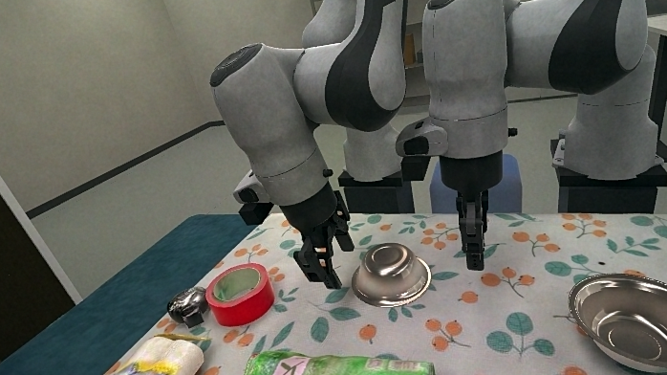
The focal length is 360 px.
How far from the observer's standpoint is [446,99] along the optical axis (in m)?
0.385

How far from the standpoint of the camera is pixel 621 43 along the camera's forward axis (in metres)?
0.312

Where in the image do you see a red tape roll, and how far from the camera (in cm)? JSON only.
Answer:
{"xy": [263, 295], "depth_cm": 56.4}

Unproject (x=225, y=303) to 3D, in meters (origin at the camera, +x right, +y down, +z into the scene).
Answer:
(-0.164, 0.175, 0.547)

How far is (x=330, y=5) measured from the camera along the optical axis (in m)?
0.706

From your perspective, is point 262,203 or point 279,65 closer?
point 279,65

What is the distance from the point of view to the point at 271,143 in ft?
1.305

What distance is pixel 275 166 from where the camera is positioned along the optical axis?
1.357ft

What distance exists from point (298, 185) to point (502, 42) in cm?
26.8

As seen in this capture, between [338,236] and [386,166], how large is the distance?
1.140 feet

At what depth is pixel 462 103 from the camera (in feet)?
1.236

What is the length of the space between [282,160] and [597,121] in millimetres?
603

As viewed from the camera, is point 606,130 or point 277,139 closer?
point 277,139

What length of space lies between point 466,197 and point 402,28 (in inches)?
8.33

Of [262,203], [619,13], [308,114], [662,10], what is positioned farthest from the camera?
[662,10]

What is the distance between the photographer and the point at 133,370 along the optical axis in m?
0.465

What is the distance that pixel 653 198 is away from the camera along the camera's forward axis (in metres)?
0.646

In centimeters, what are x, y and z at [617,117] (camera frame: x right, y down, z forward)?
(51.0, -12.6, 62.1)
